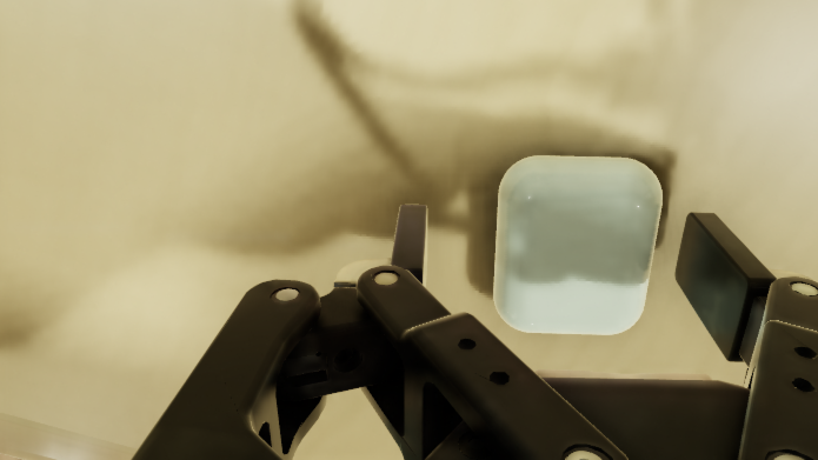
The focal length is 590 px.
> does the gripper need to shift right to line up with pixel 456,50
No
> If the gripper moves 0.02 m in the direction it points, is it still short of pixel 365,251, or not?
No
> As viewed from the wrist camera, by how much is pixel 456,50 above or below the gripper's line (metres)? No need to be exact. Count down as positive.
-0.05
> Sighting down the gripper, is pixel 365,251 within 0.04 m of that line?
No
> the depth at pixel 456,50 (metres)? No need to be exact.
0.16
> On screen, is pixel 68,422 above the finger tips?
No
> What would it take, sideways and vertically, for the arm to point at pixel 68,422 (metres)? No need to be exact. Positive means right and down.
(-0.17, 0.08)
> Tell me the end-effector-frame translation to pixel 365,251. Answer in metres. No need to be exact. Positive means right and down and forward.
(-0.05, 0.01, 0.01)
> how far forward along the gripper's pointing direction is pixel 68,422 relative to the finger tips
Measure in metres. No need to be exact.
0.01
